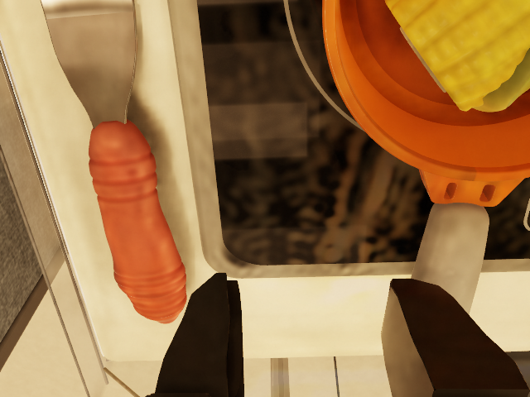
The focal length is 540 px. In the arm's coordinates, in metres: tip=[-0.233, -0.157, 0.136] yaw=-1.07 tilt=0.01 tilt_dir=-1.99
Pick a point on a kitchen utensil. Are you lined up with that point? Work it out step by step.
Kitchen utensil: pixel (74, 31)
Where the gripper would land: (301, 207)
Error right in the picture ≈ -0.063 m
Error up in the picture ≈ 0.057 m
Picture right, in the arm's axes = (cos(yaw), sin(yaw)) = (cos(-1.07), sin(-1.07)) = (0.480, -0.877)
Picture up, in the arm's axes = (-sin(yaw), cos(yaw)) = (0.877, 0.480)
Move = error right × picture right + error up × picture up = -0.063 × (0.480, -0.877) + 0.057 × (0.877, 0.480) = (0.020, 0.083) m
New position = tip + move = (-0.233, -0.157) + (0.020, 0.083) = (-0.213, -0.074) m
Distance to move = √(0.020² + 0.083²) = 0.085 m
Lined up (within 0.02 m)? 0.085 ≥ 0.02, so no
